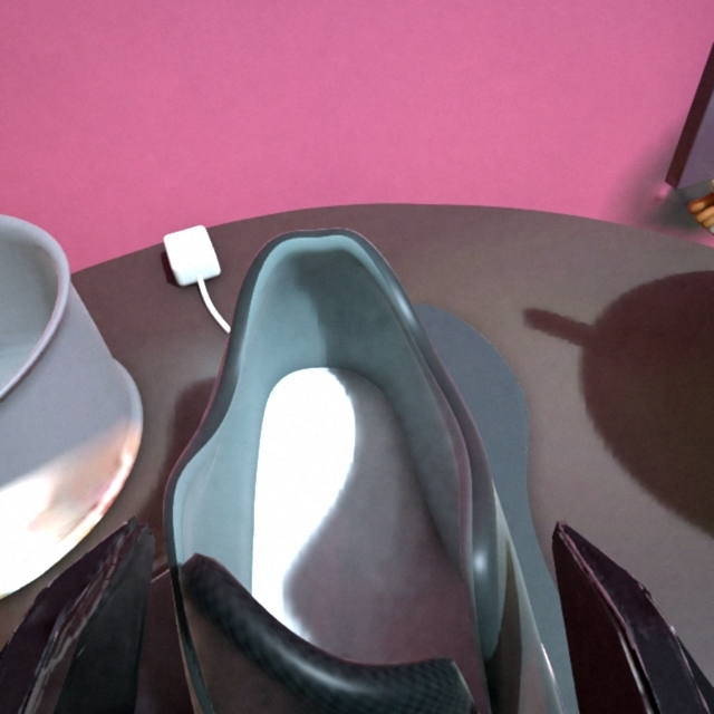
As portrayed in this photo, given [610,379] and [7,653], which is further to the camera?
[610,379]

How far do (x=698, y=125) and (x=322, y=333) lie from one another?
1.718 feet

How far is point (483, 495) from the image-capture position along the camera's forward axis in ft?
0.39

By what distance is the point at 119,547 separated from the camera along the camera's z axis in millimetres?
106

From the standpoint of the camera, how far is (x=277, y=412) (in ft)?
0.81

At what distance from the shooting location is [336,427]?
240 mm

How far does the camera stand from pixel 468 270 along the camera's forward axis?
379mm

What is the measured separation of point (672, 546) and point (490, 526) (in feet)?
0.60

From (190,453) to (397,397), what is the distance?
10.3 centimetres

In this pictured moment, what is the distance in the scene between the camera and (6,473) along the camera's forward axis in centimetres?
22.5

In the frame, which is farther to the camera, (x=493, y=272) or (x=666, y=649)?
(x=493, y=272)

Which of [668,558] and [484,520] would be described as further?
[668,558]

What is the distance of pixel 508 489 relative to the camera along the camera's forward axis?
10.48 inches

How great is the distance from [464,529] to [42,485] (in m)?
0.20

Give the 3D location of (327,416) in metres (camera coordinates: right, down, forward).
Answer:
(-0.013, 0.025, 0.244)

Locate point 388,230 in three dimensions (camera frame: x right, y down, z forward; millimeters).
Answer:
(23, -91, 416)

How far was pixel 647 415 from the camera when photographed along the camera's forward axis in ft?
0.96
